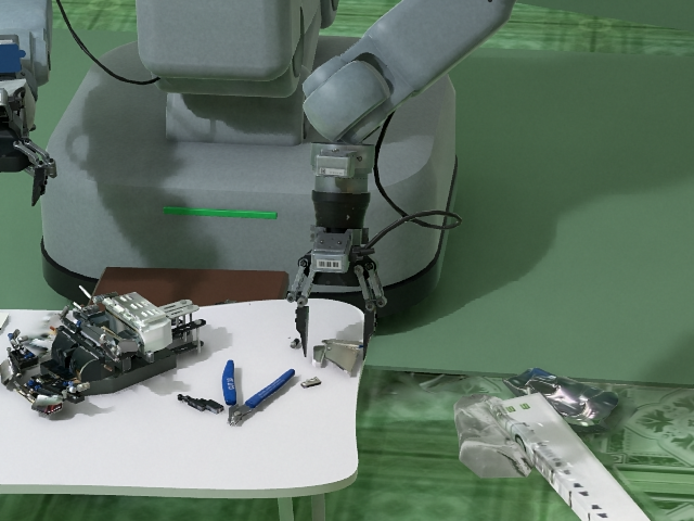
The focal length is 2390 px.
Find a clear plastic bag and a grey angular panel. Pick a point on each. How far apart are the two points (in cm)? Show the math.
Clear plastic bag: pixel (478, 449), depth ≈ 310.1 cm
Grey angular panel: pixel (335, 355), depth ≈ 280.4 cm
Difference in the image plane ≈ 22.8 cm
Depth difference = 310.1 - 280.4 = 29.7 cm
Total distance = √(difference in the image plane² + depth difference²) = √(22.8² + 29.7²) = 37.4 cm
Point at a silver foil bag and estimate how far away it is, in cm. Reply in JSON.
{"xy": [590, 414], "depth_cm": 319.2}
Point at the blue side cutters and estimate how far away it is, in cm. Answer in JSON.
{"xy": [243, 409], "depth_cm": 271.0}
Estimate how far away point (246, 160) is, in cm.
335.3
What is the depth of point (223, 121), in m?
3.38
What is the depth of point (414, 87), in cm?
278.2
